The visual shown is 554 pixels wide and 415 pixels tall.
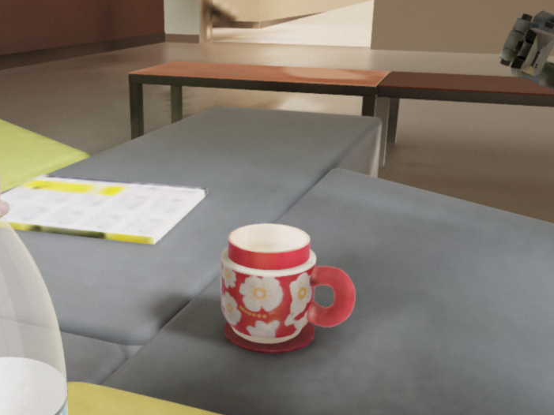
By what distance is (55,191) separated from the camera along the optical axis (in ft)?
3.560

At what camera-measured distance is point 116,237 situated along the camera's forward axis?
90.5 cm

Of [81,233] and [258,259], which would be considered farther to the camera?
[81,233]

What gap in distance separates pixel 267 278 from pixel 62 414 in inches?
13.68

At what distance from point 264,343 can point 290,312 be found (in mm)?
46

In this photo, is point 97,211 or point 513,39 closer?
point 513,39

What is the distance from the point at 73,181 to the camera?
3.734 ft

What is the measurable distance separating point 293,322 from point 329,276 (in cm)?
5.5

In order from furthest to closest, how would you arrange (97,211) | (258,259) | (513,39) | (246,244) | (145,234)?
(97,211), (145,234), (246,244), (258,259), (513,39)

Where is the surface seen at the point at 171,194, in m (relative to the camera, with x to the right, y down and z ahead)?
(-0.166, -0.021, 1.085)

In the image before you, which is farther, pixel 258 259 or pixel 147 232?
pixel 147 232

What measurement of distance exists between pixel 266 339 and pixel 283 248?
3.84 inches

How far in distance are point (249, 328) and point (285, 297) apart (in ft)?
0.154

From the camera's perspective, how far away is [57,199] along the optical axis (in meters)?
1.045

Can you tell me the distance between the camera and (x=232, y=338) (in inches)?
26.19

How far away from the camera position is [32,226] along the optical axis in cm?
92.8

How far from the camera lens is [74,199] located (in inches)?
41.23

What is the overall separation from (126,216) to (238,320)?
387 millimetres

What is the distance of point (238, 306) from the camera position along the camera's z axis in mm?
639

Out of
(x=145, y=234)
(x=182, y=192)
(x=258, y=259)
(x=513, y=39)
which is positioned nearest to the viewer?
(x=513, y=39)

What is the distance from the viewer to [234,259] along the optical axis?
0.639m

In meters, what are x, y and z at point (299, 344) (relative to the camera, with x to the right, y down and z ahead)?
(0.021, 0.131, 0.659)

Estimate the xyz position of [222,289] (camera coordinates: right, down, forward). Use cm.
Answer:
(-5.2, 7.9, 65.7)
